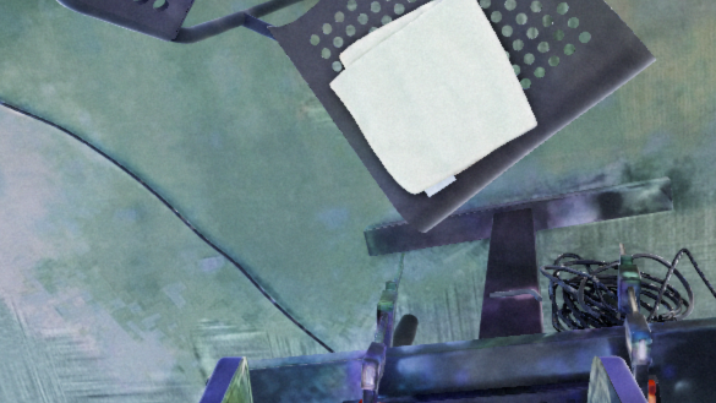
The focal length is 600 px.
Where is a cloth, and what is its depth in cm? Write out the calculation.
Location: (460, 77)
Endpoints: (366, 137), (502, 46)
Size in pixels = √((502 - 366)² + (137 - 46)²) = 164 px
Real size ≈ 20.9 cm
Depth = focal length · real size / size in pixels = 600 · 20.9 / 164 = 76.5 cm
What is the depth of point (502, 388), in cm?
56.8
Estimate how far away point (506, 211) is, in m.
1.180
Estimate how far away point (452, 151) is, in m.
0.792
